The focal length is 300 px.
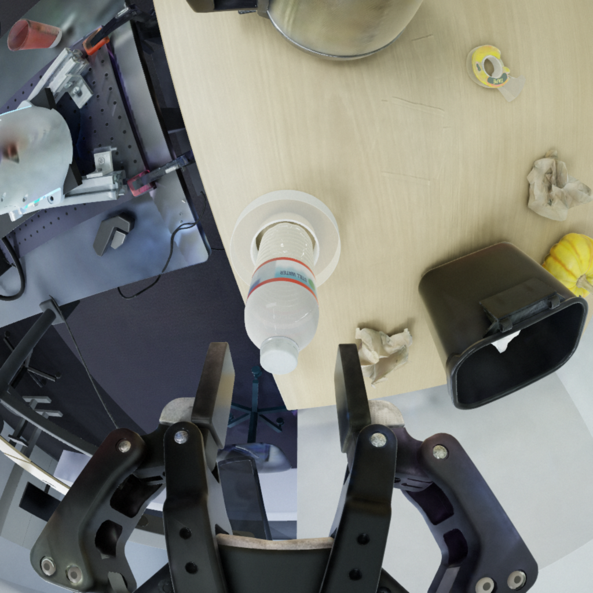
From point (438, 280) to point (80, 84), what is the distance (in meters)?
0.59

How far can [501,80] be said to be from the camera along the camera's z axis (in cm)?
21.5

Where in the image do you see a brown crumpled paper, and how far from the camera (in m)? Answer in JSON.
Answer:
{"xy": [373, 352], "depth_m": 0.407}

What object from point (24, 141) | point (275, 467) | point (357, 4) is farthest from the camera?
point (275, 467)

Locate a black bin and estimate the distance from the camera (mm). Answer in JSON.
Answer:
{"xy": [538, 307], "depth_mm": 227}

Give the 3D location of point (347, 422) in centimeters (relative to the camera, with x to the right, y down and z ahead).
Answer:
(1.6, 4.0, 8.8)

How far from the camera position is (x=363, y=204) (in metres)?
0.33

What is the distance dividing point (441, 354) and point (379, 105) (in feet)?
0.97

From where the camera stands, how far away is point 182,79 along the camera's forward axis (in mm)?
243

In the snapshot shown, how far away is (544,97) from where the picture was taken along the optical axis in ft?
0.74

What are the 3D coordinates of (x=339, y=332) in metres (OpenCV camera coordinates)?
(0.066, 0.056, 0.451)

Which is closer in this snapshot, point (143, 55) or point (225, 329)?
point (143, 55)

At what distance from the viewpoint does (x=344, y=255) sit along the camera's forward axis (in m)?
0.37

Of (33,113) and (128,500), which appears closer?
(128,500)

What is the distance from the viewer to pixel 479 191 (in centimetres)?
31.4

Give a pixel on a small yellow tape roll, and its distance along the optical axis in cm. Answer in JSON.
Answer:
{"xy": [507, 83], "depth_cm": 21.6}

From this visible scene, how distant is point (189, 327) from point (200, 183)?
834 millimetres

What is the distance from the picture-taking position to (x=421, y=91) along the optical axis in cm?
25.0

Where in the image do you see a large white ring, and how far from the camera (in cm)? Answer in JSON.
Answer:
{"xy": [282, 200], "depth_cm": 30.1}

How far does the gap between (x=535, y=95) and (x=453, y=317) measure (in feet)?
1.04

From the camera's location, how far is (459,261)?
1.167ft

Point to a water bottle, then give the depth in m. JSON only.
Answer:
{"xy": [278, 307], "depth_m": 0.219}
